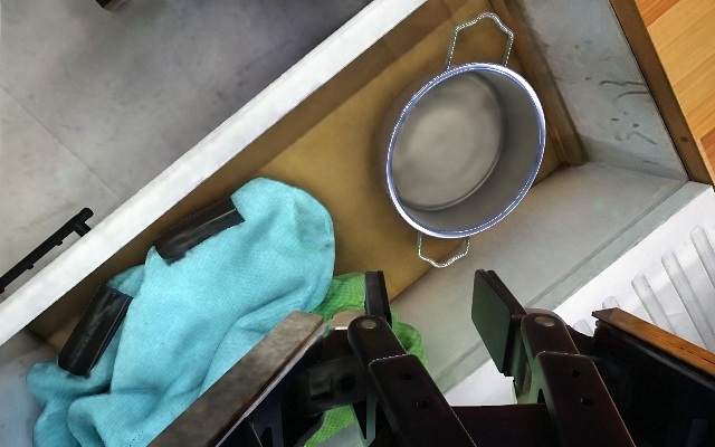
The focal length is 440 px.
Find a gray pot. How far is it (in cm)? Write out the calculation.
Location: (447, 180)
Edges: (402, 87), (525, 195)
Size in the image = sqrt((525 - 402)^2 + (195 - 87)^2) = 164 px
Actual size ≈ 9.8 cm
Distance from the camera = focal length * actual size / size in the image = 440 * 9.8 / 164 = 26.3 cm
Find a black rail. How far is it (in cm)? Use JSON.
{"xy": [25, 265], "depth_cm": 53.7}
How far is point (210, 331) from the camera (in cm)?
23.4
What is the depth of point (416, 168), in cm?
27.1
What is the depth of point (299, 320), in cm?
11.9
